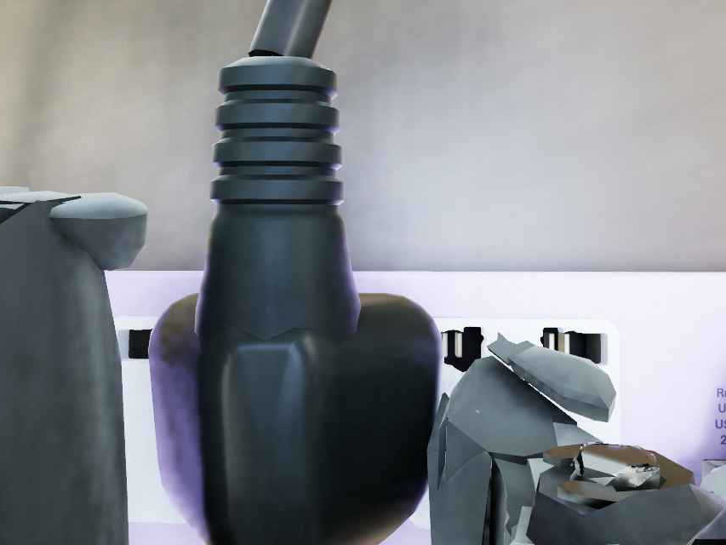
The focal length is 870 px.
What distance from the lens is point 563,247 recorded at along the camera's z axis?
0.170m

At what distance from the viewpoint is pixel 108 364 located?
89 mm

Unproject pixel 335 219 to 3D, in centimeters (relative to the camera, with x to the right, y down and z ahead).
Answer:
(-0.3, -0.5, 8.7)

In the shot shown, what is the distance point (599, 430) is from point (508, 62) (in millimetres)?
76

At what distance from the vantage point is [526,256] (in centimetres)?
17.1

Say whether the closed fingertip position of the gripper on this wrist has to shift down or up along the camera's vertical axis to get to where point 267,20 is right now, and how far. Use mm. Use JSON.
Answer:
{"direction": "up", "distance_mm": 44}

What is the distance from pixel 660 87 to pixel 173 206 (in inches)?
3.93

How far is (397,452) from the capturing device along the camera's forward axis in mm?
94

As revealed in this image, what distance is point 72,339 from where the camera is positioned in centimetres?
7.7

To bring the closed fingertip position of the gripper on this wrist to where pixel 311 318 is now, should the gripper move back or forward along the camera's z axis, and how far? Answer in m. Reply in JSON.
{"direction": "back", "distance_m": 0.020}

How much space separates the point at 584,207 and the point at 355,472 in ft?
0.326

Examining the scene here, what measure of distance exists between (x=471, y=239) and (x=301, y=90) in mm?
92

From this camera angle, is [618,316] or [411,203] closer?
[618,316]

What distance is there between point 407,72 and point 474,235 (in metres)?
0.035

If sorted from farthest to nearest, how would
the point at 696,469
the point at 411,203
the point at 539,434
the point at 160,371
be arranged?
1. the point at 411,203
2. the point at 696,469
3. the point at 160,371
4. the point at 539,434

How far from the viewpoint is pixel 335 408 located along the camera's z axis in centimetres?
8.5

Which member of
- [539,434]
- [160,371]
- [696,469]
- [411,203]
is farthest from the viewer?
[411,203]

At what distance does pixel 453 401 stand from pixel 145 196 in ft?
0.354

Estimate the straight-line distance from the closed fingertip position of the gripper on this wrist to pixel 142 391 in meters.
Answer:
0.048

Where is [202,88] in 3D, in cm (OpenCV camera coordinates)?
(-3.3, -3.7, 17.7)

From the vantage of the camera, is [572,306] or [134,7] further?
[134,7]

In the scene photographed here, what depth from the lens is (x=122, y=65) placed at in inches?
7.02

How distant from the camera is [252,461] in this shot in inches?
3.30

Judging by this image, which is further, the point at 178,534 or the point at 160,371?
the point at 178,534

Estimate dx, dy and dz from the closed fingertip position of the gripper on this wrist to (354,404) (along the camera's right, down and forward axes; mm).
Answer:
(7, -5, -17)

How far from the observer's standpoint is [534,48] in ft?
0.566

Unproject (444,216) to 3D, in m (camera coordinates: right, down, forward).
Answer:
(0.016, -0.011, 0.172)
